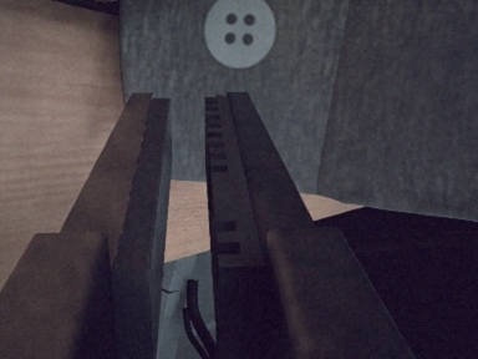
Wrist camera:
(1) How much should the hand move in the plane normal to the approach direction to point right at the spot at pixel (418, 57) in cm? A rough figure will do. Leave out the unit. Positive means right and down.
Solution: [5, -1]
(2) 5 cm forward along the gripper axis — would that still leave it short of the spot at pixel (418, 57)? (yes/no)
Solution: No.
